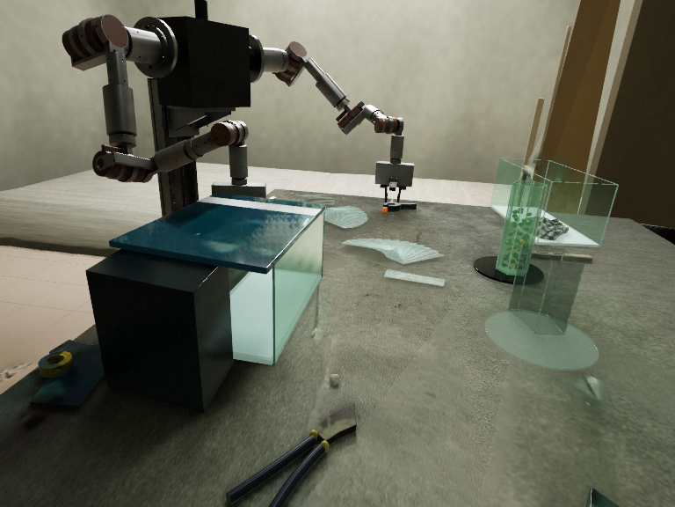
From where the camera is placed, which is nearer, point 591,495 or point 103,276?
point 591,495

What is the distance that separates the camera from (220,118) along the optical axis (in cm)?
165.0

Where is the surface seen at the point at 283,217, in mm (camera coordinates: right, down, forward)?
(-102, -67, 798)

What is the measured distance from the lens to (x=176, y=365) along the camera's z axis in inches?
22.62

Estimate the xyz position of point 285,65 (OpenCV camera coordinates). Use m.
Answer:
(-0.220, -0.789, 1.780)

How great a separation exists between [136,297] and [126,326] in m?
0.055

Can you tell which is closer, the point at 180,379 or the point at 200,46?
the point at 180,379

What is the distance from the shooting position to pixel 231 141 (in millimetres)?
1048

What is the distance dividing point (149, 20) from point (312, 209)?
93.9 centimetres

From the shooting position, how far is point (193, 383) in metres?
0.576

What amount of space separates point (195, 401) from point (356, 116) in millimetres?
1457

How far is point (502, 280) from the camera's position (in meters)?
1.054

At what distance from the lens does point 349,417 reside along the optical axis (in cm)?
58.4

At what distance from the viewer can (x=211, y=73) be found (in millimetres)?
1470

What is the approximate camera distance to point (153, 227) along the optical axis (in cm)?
71.0

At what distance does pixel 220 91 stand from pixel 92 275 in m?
1.139

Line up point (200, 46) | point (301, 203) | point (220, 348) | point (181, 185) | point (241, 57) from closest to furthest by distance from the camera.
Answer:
point (220, 348), point (301, 203), point (200, 46), point (241, 57), point (181, 185)
